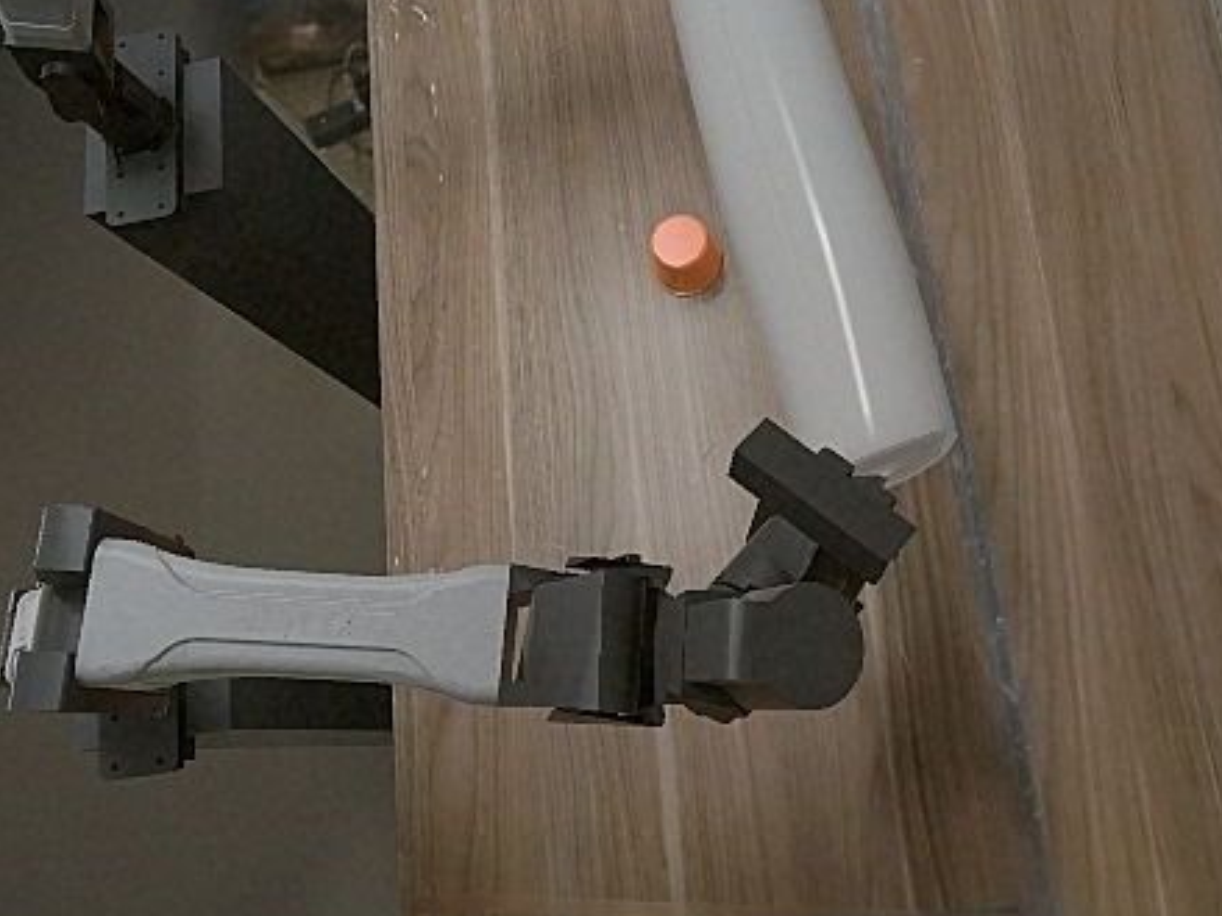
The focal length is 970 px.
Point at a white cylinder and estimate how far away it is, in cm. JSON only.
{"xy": [881, 380], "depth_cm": 58.2}
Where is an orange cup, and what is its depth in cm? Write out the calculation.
Position in the image: (677, 271)
Opposite edges: (687, 215), (687, 297)
Apparent size = 297 - 215 = 82 px
Real size ≈ 6.6 cm
Depth = focal length × real size / apparent size = 970 × 6.6 / 82 = 78.1 cm
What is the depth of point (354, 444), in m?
1.81
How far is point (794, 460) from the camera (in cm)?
45.9
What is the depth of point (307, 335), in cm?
120.9
